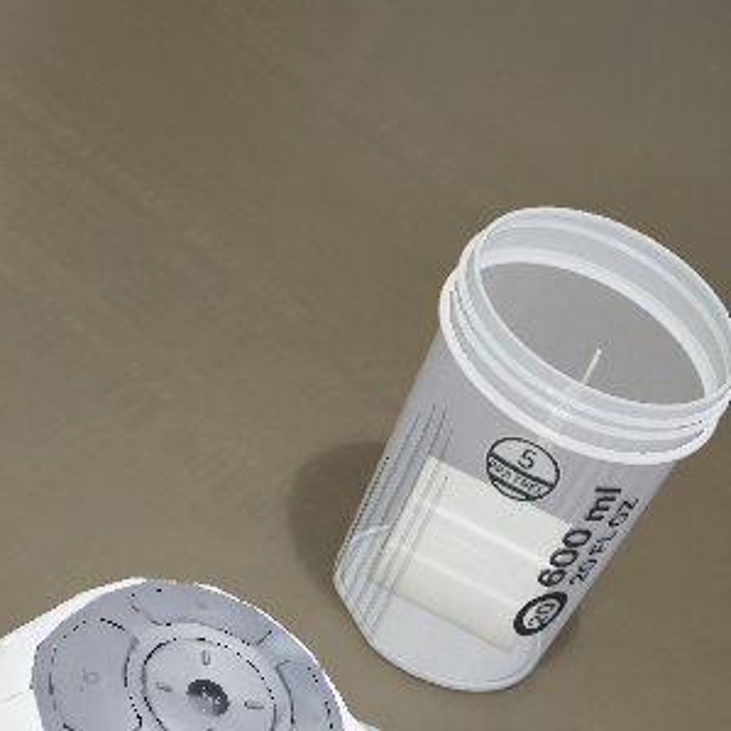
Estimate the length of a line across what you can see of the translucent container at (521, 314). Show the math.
Real size: about 15.3 cm
Edges: (420, 676), (640, 235)
Size in the image = sqrt((640 - 420)^2 + (676 - 235)^2) = 493 px
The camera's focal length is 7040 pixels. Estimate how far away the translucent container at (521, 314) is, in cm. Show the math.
Depth = focal length * real size / size in the image = 7040 * 15.3 / 493 = 218.5 cm
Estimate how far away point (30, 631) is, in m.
1.567
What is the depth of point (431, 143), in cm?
240.5
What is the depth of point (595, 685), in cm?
221.3
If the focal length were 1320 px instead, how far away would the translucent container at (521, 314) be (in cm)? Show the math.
Depth = focal length * real size / size in the image = 1320 * 15.3 / 493 = 41.0 cm
